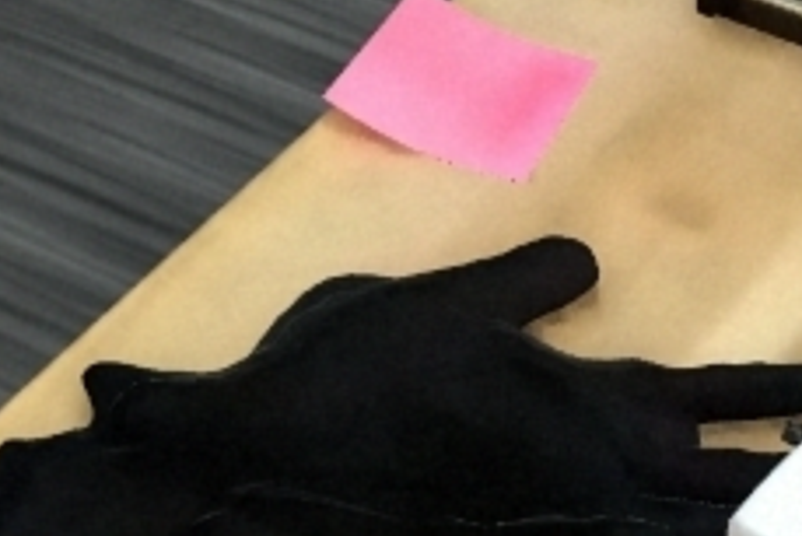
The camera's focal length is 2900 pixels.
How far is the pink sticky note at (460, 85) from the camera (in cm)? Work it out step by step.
Physical size ≈ 7.6 cm
Edge pixels: (368, 44), (557, 129)
Apparent size = √((557 − 368)² + (129 − 44)²) = 207 px
Distance from the camera = focal length × physical size / apparent size = 2900 × 7.6 / 207 = 106.5 cm
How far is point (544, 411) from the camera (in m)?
0.87
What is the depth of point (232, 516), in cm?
83.2
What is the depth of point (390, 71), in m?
1.03
